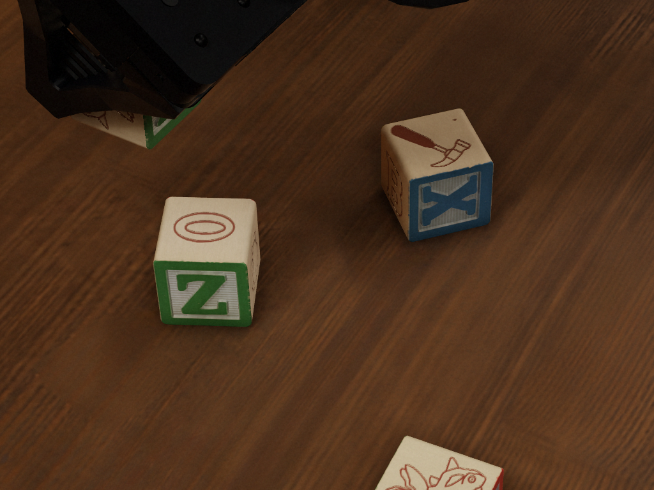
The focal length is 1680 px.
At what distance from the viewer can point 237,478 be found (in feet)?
1.666

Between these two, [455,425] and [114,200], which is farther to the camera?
[114,200]

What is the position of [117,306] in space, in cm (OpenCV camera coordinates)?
(-7.0, 2.1, 56.1)

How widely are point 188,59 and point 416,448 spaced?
12.9 centimetres

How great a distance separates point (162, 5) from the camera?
43.2 cm

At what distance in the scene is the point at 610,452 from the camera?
51.1 cm

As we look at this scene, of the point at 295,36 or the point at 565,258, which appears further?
the point at 295,36

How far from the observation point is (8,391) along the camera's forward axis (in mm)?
535

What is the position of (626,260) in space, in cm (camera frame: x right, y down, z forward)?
(10.1, 0.5, 57.0)

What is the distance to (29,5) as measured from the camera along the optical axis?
477 mm

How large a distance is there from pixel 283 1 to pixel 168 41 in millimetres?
41

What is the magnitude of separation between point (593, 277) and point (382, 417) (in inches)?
3.68

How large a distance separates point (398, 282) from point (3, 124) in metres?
0.169

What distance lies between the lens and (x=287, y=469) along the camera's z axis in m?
0.510

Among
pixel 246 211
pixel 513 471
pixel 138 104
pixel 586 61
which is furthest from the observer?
pixel 586 61

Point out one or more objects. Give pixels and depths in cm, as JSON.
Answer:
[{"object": "cube", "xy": [190, 272], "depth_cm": 53.7}]

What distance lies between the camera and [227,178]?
0.605 meters

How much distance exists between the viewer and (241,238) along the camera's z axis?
0.539 meters
